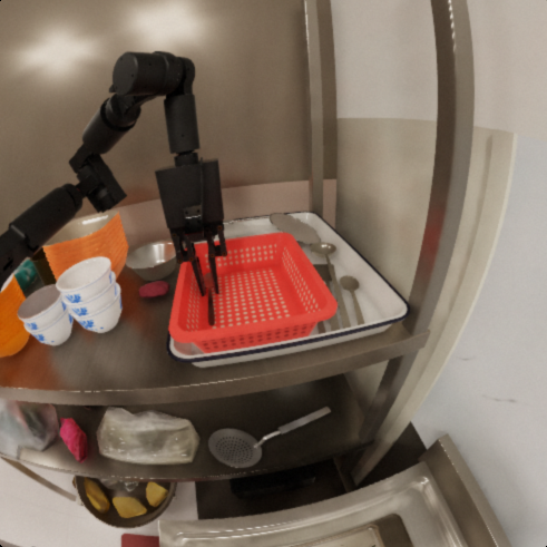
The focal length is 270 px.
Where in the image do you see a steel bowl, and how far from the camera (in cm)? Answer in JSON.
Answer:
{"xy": [158, 260], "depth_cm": 63.0}

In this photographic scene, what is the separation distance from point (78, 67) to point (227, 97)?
1.601 ft

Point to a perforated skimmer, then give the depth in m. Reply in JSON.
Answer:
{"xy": [232, 452], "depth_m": 0.595}

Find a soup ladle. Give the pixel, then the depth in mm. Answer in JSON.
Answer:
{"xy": [320, 248], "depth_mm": 625}

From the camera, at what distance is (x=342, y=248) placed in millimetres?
584

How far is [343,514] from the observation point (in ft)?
1.15

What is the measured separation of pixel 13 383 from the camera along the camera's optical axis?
0.942 ft

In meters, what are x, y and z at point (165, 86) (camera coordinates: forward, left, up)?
(0.262, 0.138, 0.239)

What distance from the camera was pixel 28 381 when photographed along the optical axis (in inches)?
11.77

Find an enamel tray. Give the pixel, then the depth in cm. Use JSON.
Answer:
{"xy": [386, 305], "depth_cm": 42.1}

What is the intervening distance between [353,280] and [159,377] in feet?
1.28

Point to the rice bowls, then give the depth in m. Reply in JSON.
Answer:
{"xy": [81, 294], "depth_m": 0.350}

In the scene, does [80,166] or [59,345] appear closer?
[59,345]

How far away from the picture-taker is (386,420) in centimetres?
67.2

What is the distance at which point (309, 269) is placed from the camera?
0.43 meters

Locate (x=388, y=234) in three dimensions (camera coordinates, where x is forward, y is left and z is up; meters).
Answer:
(0.588, -0.273, 0.093)

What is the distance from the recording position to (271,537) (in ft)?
1.05

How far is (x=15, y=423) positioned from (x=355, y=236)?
1357mm

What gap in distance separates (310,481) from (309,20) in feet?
5.43

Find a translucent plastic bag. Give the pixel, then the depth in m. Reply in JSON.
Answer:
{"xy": [129, 433], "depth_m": 0.600}

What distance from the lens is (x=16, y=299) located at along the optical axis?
34.3 cm

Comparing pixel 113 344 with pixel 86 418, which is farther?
pixel 86 418
